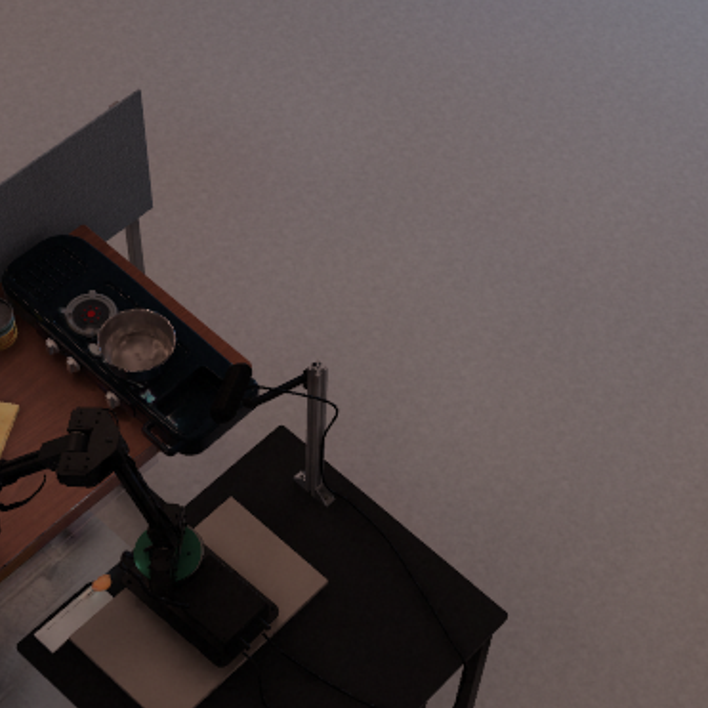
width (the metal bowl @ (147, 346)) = 12 centimeters
